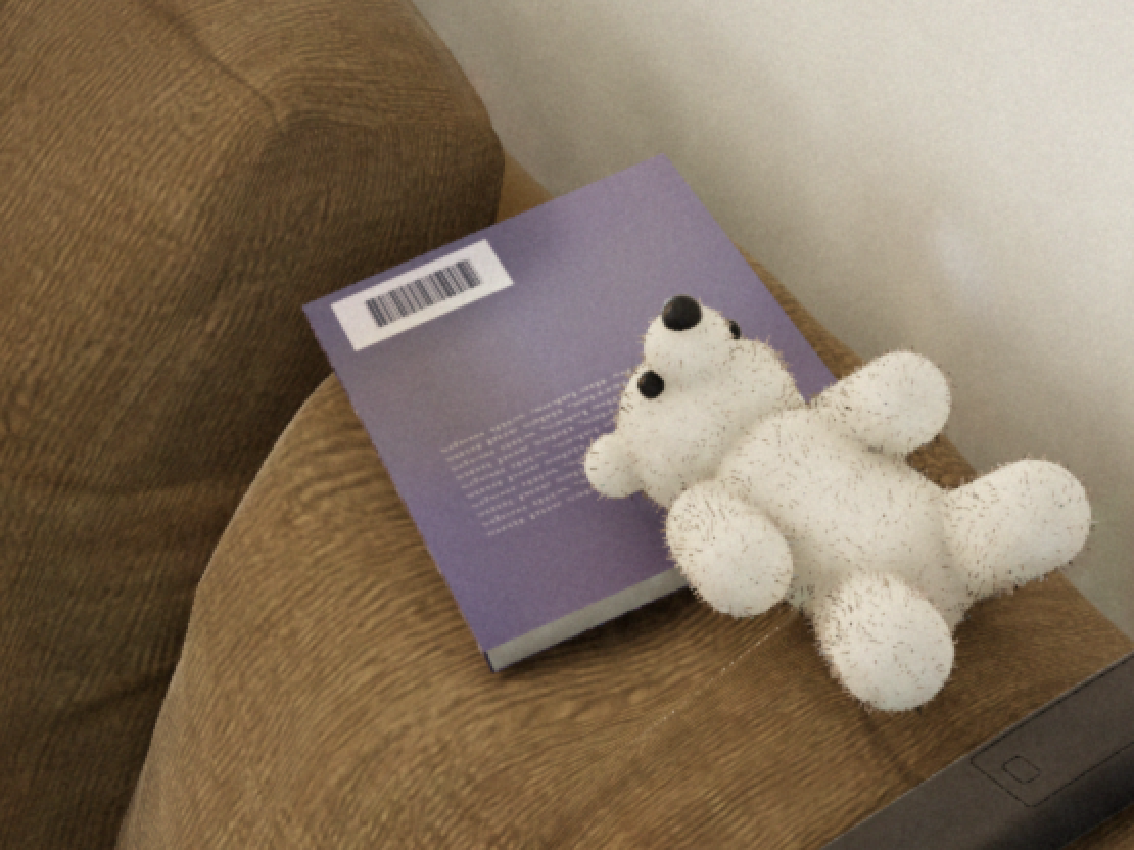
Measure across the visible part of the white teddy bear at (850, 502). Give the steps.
Physical size ≈ 14.1 cm
Endpoints: (641, 363), (992, 597)
Size in the image = √((992 - 641)² + (597 - 363)²) = 422 px
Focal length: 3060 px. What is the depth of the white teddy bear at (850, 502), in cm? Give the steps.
Depth = focal length × physical size / size in the image = 3060 × 14.1 / 422 = 102.2 cm
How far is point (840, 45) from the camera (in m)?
1.280
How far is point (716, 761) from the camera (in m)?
0.976
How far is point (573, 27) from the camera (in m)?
1.507
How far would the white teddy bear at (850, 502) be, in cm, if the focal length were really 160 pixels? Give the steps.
Depth = focal length × physical size / size in the image = 160 × 14.1 / 422 = 5.3 cm
